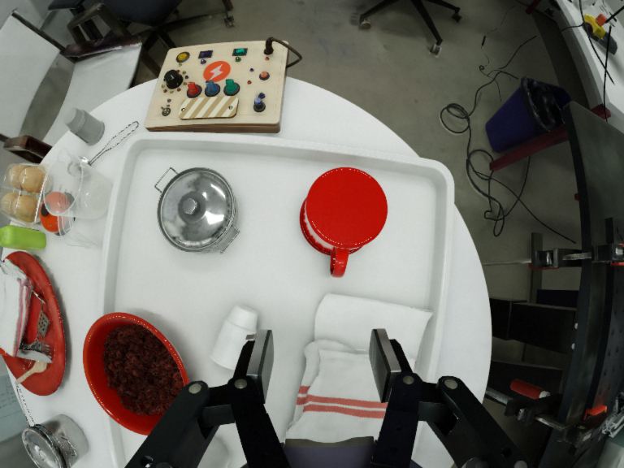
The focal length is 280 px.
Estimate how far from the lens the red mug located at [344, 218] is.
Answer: 10.4 inches
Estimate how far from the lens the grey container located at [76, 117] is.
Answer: 11.4 inches
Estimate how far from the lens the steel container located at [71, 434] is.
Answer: 10.3 inches
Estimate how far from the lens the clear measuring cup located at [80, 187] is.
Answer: 10.2 inches
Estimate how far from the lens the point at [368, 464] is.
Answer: 2.7 inches
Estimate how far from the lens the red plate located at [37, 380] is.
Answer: 11.1 inches
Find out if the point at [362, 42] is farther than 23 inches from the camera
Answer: Yes
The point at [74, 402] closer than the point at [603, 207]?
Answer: No
